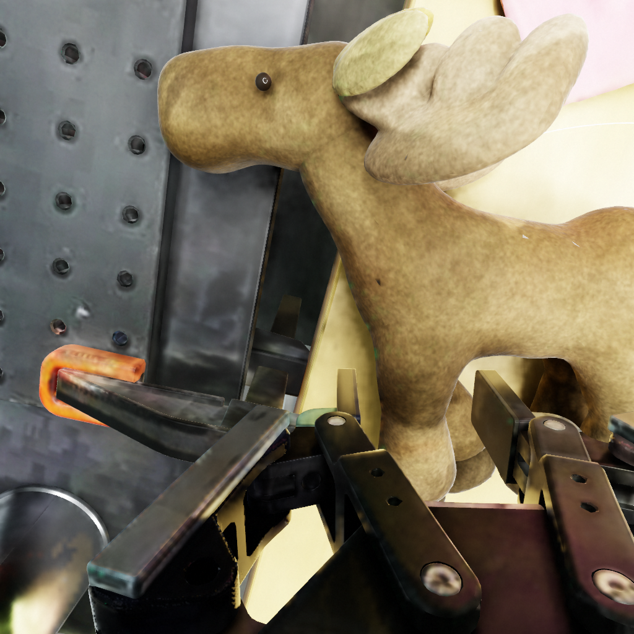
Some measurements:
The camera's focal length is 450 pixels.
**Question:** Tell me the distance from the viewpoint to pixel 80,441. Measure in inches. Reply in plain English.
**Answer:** The camera is separated from pixel 80,441 by 8.4 in.

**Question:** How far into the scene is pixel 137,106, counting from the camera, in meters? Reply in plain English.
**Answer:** Pixel 137,106 is at a depth of 0.162 m.

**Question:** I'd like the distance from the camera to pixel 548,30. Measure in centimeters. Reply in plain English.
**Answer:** The range from the camera to pixel 548,30 is 9.5 cm.

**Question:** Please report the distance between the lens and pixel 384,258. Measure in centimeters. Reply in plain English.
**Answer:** From the lens, pixel 384,258 is about 13.3 cm away.

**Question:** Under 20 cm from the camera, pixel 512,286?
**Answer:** yes

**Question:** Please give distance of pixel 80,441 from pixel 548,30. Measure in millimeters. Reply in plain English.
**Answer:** The direct distance between pixel 80,441 and pixel 548,30 works out to 232 mm.

